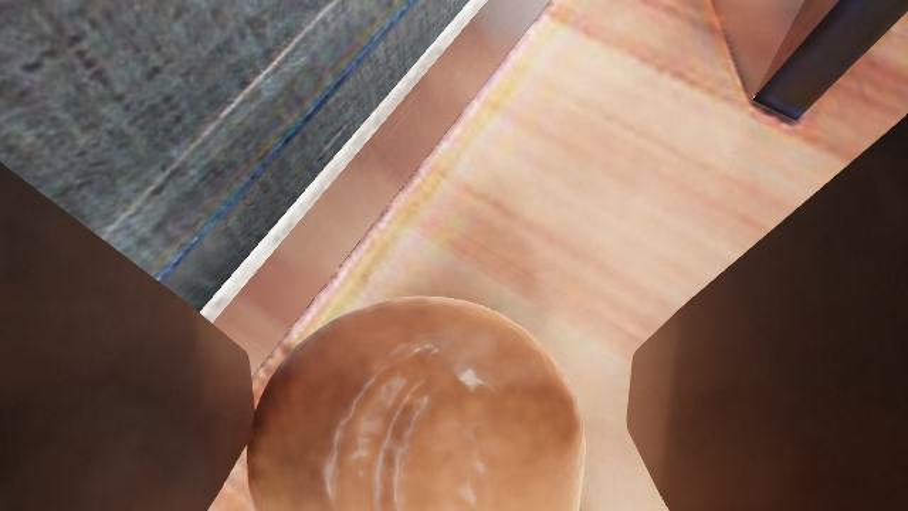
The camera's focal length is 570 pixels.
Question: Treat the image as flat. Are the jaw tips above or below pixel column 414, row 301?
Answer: Below.

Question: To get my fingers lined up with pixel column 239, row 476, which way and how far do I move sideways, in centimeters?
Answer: 3.4 cm left.

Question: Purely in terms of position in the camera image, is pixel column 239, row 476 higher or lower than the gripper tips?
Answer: Lower.

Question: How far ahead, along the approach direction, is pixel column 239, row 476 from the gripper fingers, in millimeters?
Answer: 10 mm.

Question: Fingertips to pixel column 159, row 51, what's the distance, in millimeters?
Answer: 102 mm.

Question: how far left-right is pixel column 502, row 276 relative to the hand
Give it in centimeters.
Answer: 1.1 cm right.

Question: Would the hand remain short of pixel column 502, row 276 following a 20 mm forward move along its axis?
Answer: Yep.

